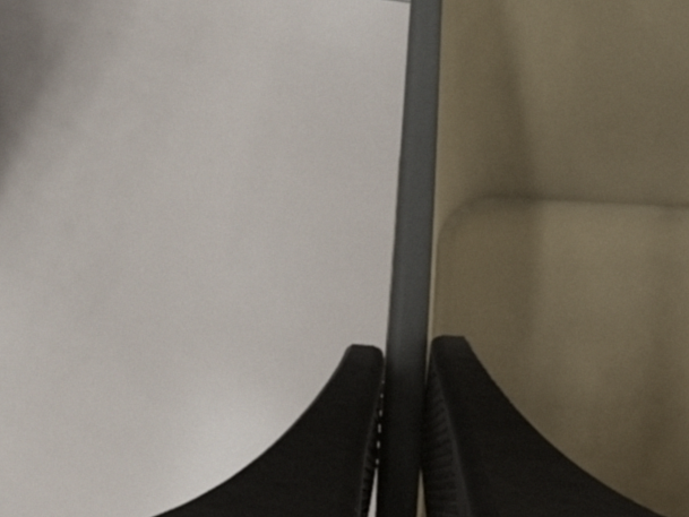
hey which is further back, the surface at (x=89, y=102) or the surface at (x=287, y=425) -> the surface at (x=89, y=102)
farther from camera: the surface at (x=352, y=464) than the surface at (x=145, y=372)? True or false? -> false
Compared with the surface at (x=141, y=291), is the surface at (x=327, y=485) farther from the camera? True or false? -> false
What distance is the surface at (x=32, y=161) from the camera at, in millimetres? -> 367 millimeters
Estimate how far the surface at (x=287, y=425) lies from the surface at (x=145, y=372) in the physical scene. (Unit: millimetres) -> 79 millimeters
